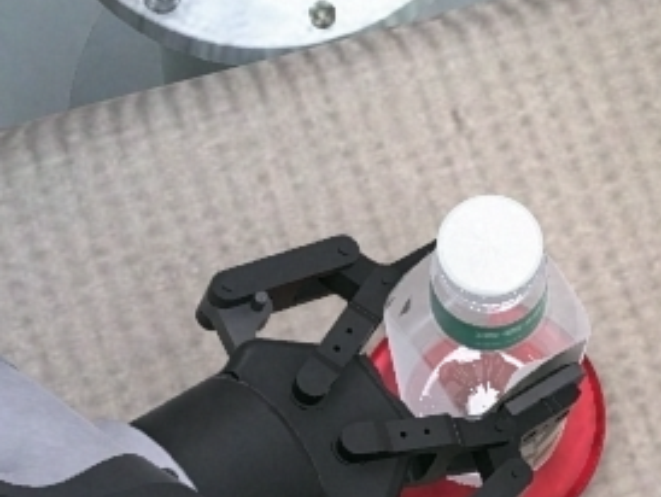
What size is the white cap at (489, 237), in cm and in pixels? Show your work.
Actual span ≈ 3.8 cm
Edges: (489, 196), (489, 306)
Apparent span = 306 - 196 = 110 px
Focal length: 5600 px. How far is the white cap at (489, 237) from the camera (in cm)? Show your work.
Distance from the camera = focal length * actual span / apparent span = 5600 * 3.8 / 110 = 193.5 cm
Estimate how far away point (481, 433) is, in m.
2.001
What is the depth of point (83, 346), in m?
2.143
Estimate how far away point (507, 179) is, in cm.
217.2
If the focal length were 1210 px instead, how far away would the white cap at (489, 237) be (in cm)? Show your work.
Distance from the camera = focal length * actual span / apparent span = 1210 * 3.8 / 110 = 41.8 cm
